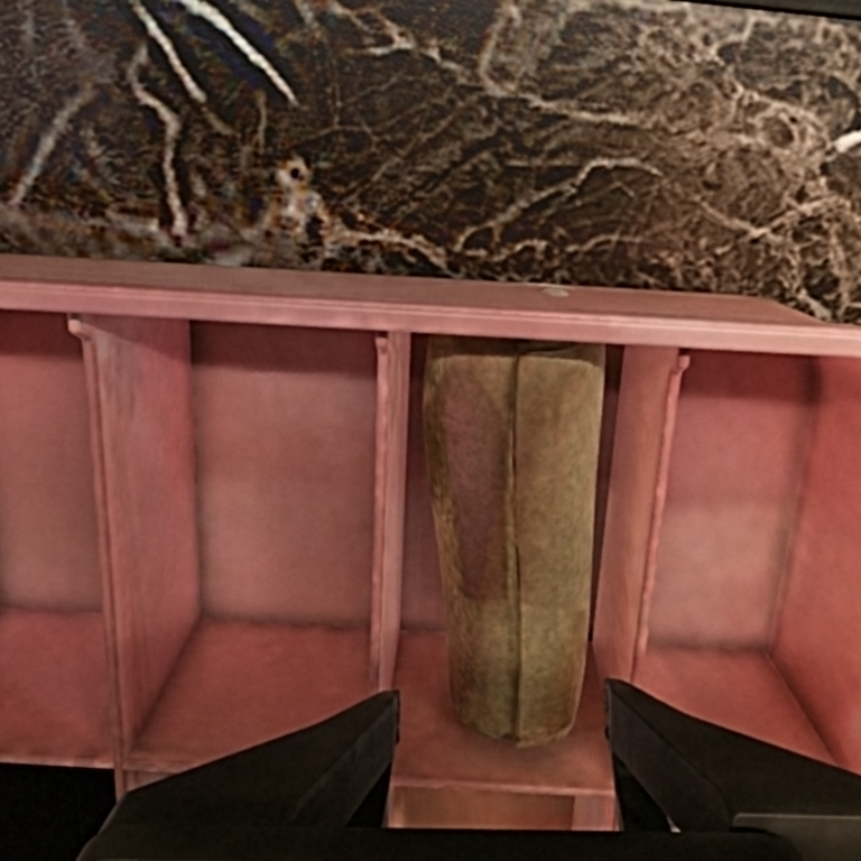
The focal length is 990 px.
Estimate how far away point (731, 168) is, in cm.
25.2
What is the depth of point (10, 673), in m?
0.264
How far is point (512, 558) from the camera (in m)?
0.223
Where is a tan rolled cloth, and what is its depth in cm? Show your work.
Position in the image: (514, 563)
Edge pixels: (437, 538), (592, 546)
Apparent size = √((592 − 437)² + (546 − 538)²) = 155 px
Real size ≈ 3.7 cm
Distance = focal length × real size / apparent size = 990 × 3.7 / 155 = 23.6 cm
